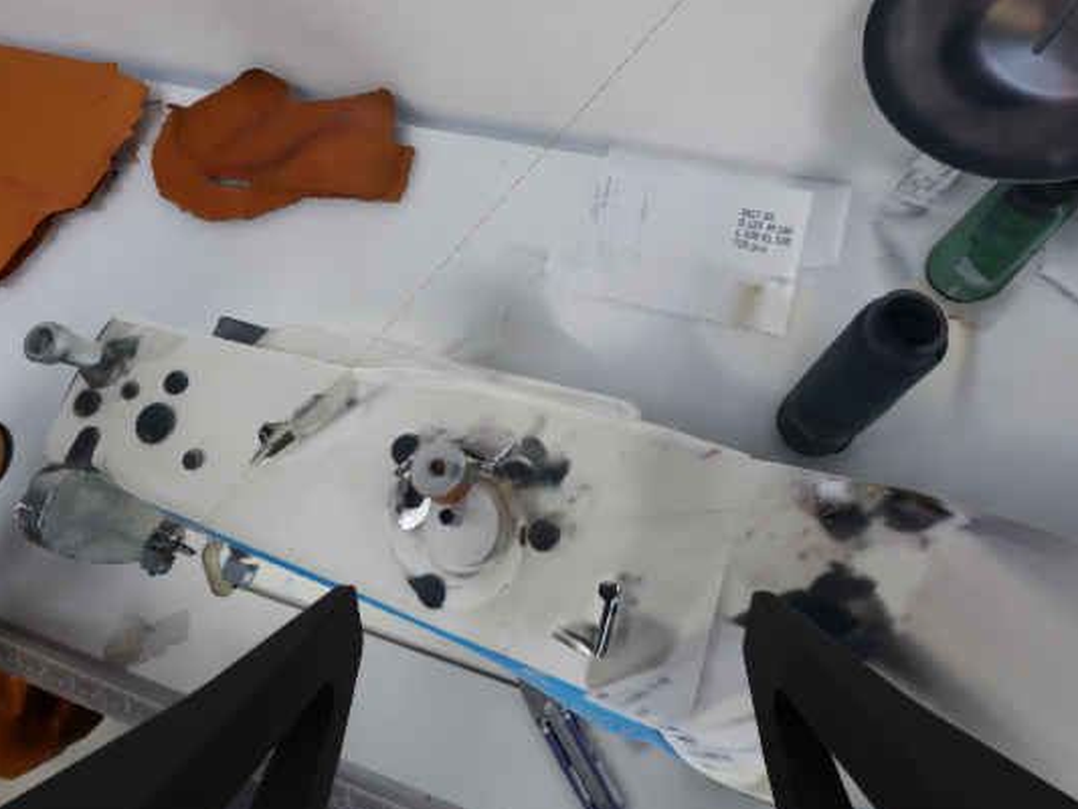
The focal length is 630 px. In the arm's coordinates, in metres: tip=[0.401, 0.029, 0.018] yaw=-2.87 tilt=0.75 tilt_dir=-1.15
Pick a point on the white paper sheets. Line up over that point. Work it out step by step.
White paper sheets: at (704, 249)
Spot straight below the gripper: (593, 598)
Gap right in the picture ~ 0.073 m
Gap up in the picture ~ 0.250 m
Picture right, in the arm's axes = (cos(yaw), sin(yaw)) = (cos(-2.87), sin(-2.87)) = (-0.963, -0.268)
Picture up, in the arm's axes = (-sin(yaw), cos(yaw)) = (0.268, -0.963)
Move = gap right * picture right + gap up * picture up = 0.073 * (-0.963, -0.268) + 0.250 * (0.268, -0.963) = (-0.003, -0.260) m
New position = tip + move = (0.401, 0.029) + (-0.003, -0.260) = (0.398, -0.231) m
Distance to move = sqrt((-0.003)**2 + (-0.260)**2) = 0.260 m
Lined up before moving (within 0.02 m)? 0.260 >= 0.02, so no
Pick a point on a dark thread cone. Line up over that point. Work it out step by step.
Dark thread cone: at (901, 326)
Spot straight below the gripper: (593, 598)
Gap right in the picture ~ 0.127 m
Gap up in the picture ~ 0.110 m
Picture right, in the arm's axes = (cos(yaw), sin(yaw)) = (cos(-2.87), sin(-2.87)) = (-0.963, -0.268)
Picture up, in the arm's axes = (-sin(yaw), cos(yaw)) = (0.268, -0.963)
Move = gap right * picture right + gap up * picture up = 0.127 * (-0.963, -0.268) + 0.110 * (0.268, -0.963) = (-0.093, -0.140) m
New position = tip + move = (0.401, 0.029) + (-0.093, -0.140) = (0.308, -0.111) m
Distance to move = sqrt((-0.093)**2 + (-0.140)**2) = 0.168 m
Lined up before moving (within 0.02 m)? 0.168 >= 0.02, so no
